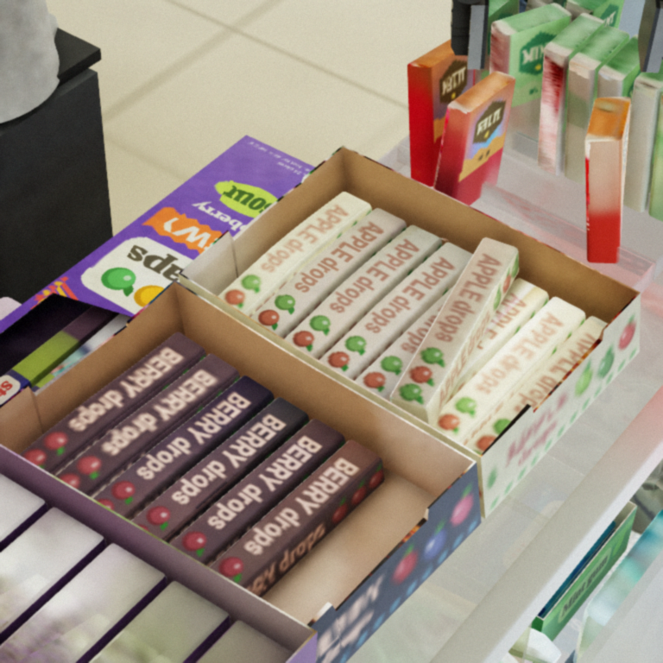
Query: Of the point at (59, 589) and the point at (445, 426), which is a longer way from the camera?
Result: the point at (445, 426)
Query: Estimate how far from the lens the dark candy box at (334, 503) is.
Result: 57.9 centimeters
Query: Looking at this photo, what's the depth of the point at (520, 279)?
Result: 67.0 centimeters
